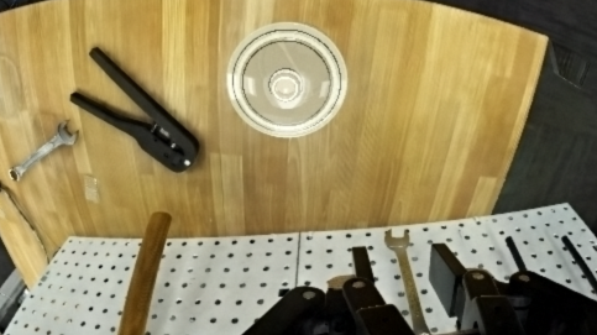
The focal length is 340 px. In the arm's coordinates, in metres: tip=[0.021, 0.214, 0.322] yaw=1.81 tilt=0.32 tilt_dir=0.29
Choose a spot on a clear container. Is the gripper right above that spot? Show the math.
Clear container: pixel (281, 67)
Spot straight below the gripper: (358, 114)
Error right in the image: about -0.066 m
Error up in the image: about 0.075 m
Image right, in the arm's axes = (cos(yaw), sin(yaw)) = (cos(1.81), sin(1.81)) = (-0.237, 0.972)
Image up, in the arm's axes = (-sin(yaw), cos(yaw)) = (-0.972, -0.237)
Move = error right * image right + error up * image up = -0.066 * (-0.237, 0.972) + 0.075 * (-0.972, -0.237) = (-0.057, -0.082) m
Target = tip + move = (0.021, 0.214) + (-0.057, -0.082) = (-0.036, 0.132) m
Distance to move = sqrt((-0.057)^2 + (-0.082)^2) = 0.100 m
Lined up (within 0.02 m)? 0.100 >= 0.02, so no
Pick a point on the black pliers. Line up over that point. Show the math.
Black pliers: pixel (166, 132)
Spot straight below the gripper: (358, 114)
Error right in the image: about -0.221 m
Error up in the image: about -0.007 m
Image right, in the arm's axes = (cos(yaw), sin(yaw)) = (cos(1.81), sin(1.81)) = (-0.237, 0.972)
Image up, in the arm's axes = (-sin(yaw), cos(yaw)) = (-0.972, -0.237)
Move = error right * image right + error up * image up = -0.221 * (-0.237, 0.972) + (-0.007) * (-0.972, -0.237) = (0.059, -0.213) m
Target = tip + move = (0.021, 0.214) + (0.059, -0.213) = (0.080, 0.001) m
Distance to move = sqrt(0.059^2 + (-0.213)^2) = 0.221 m
Lined up already (within 0.02 m)? 0.221 >= 0.02, so no
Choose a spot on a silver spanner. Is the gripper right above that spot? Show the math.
Silver spanner: pixel (69, 140)
Spot straight below the gripper: (358, 114)
Error right in the image: about -0.380 m
Error up in the image: about -0.003 m
Image right, in the arm's axes = (cos(yaw), sin(yaw)) = (cos(1.81), sin(1.81)) = (-0.237, 0.972)
Image up, in the arm's axes = (-sin(yaw), cos(yaw)) = (-0.972, -0.237)
Move = error right * image right + error up * image up = -0.380 * (-0.237, 0.972) + (-0.003) * (-0.972, -0.237) = (0.093, -0.369) m
Target = tip + move = (0.021, 0.214) + (0.093, -0.369) = (0.114, -0.155) m
Distance to move = sqrt(0.093^2 + (-0.369)^2) = 0.381 m
Lined up (within 0.02 m)? 0.381 >= 0.02, so no
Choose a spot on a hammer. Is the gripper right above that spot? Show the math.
Hammer: pixel (150, 266)
Spot straight below the gripper: (358, 114)
Error right in the image: about -0.220 m
Error up in the image: about -0.105 m
Image right, in the arm's axes = (cos(yaw), sin(yaw)) = (cos(1.81), sin(1.81)) = (-0.237, 0.972)
Image up, in the arm's axes = (-sin(yaw), cos(yaw)) = (-0.972, -0.237)
Move = error right * image right + error up * image up = -0.220 * (-0.237, 0.972) + (-0.105) * (-0.972, -0.237) = (0.154, -0.189) m
Target = tip + move = (0.021, 0.214) + (0.154, -0.189) = (0.175, 0.025) m
Distance to move = sqrt(0.154^2 + (-0.189)^2) = 0.244 m
Lined up (within 0.02 m)? 0.244 >= 0.02, so no
